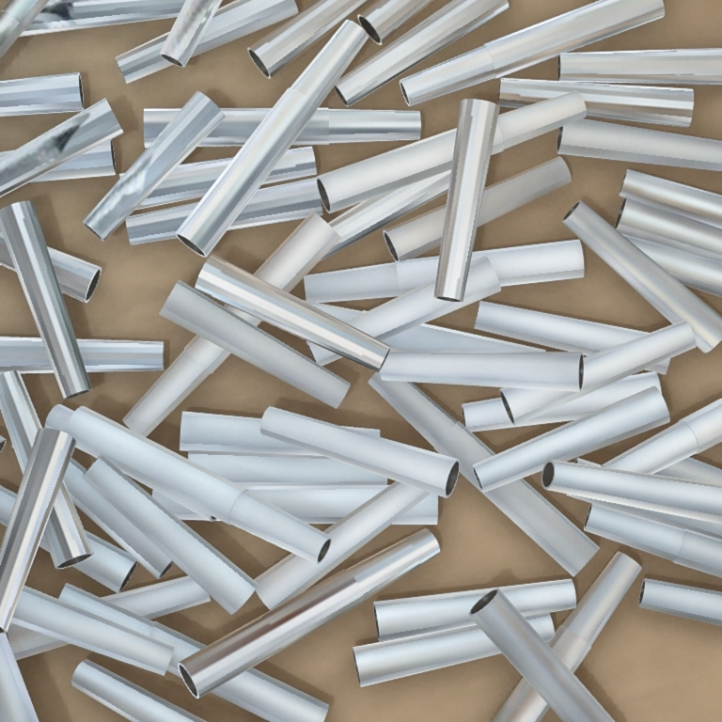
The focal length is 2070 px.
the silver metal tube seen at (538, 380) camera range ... 426 millimetres
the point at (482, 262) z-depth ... 436 millimetres
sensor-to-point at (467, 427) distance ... 440 millimetres
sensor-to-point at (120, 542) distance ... 433 millimetres
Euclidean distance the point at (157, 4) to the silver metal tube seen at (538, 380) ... 118 millimetres
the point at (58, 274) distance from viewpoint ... 440 millimetres
